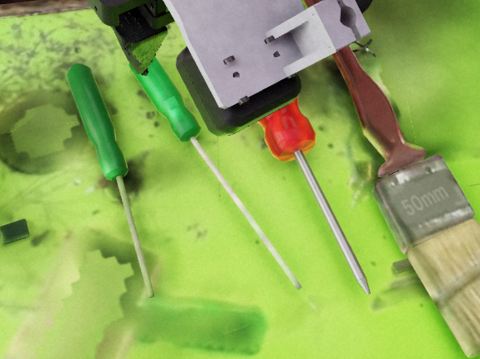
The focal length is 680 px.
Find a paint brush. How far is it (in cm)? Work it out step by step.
Pixel: (451, 245)
Endpoints: (385, 219), (454, 177)
Span in the image = √((454 − 385)² + (219 − 177)²) = 81 px
Real span ≈ 5.1 cm
Distance = focal length × real span / span in the image = 680 × 5.1 / 81 = 42.8 cm
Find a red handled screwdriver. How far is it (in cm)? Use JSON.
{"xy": [289, 138], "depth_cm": 40.1}
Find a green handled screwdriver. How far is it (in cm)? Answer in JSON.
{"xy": [172, 102], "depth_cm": 42.1}
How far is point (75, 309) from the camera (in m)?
0.374
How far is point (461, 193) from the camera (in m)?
0.409
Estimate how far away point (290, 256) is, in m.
0.398
